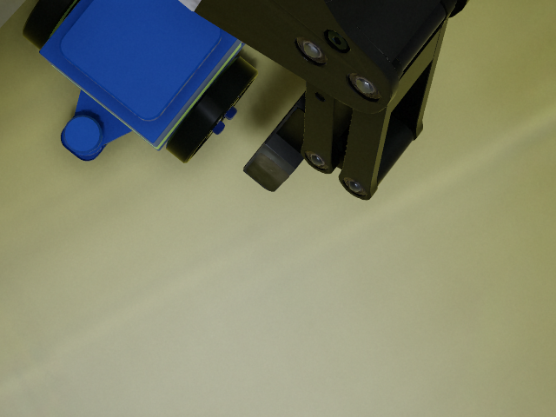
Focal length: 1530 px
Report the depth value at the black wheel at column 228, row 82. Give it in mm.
About 336 millimetres
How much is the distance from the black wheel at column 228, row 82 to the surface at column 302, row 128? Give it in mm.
About 57 millimetres
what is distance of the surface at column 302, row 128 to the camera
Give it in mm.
About 282 millimetres
